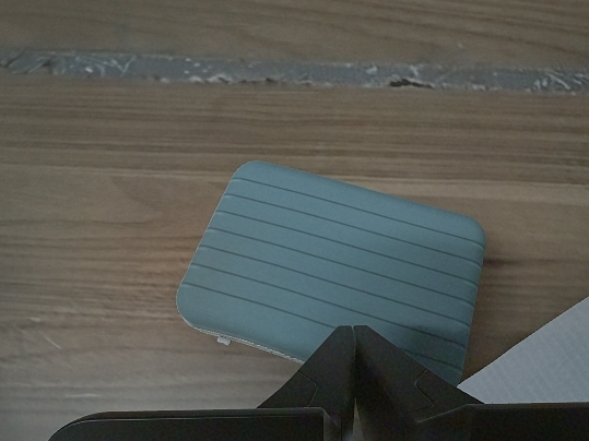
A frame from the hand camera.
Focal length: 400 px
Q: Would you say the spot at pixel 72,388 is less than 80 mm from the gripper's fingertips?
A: no
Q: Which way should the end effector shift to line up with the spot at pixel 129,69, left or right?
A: left
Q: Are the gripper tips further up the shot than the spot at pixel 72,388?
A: yes
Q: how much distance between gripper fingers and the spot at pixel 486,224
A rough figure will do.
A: 0.13 m
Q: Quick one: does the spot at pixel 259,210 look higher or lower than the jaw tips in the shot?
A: higher
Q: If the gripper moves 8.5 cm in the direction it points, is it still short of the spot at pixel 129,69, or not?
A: yes
